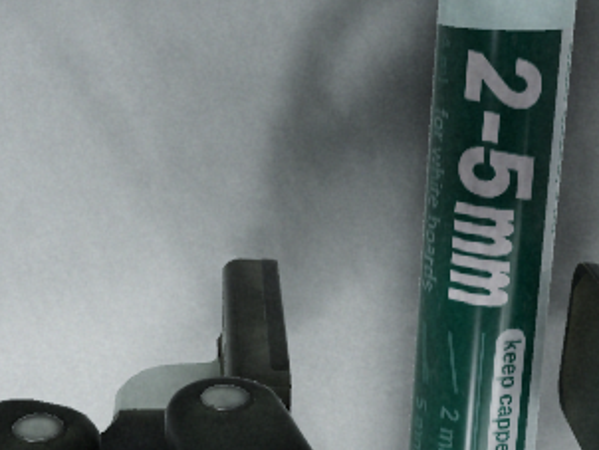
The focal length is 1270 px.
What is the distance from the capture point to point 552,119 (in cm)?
16.8

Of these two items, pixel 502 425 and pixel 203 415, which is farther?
pixel 502 425

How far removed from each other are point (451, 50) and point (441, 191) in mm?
18

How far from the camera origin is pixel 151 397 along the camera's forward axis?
5.41 inches

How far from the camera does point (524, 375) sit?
0.576 feet

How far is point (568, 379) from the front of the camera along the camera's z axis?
0.17 meters

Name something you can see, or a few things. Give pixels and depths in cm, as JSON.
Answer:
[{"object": "green marker", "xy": [508, 123], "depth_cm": 16.6}]

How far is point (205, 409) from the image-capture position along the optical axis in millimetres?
124

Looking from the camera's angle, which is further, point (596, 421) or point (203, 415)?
point (596, 421)

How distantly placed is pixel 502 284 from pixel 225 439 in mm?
63

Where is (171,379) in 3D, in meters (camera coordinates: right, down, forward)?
(-0.014, 0.017, 0.141)

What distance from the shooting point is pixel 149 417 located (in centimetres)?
13.4

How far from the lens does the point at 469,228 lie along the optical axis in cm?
17.0

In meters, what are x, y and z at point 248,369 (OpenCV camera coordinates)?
(-0.005, 0.016, 0.138)

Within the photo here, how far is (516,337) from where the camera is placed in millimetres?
173

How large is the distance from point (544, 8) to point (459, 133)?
1.9 cm

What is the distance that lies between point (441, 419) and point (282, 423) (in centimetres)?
6.0
